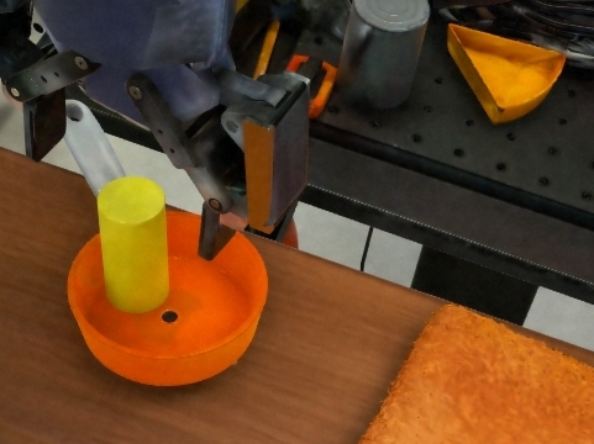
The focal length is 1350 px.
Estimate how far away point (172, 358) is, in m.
0.58
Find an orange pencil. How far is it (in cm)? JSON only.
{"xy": [258, 69], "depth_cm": 79.2}
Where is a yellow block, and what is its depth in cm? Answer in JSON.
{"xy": [132, 243], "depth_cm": 59.0}
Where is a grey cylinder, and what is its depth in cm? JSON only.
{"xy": [372, 79], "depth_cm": 75.7}
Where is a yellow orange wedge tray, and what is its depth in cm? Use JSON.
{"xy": [501, 77], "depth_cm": 79.9}
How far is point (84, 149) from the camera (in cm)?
64.5
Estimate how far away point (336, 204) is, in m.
0.76
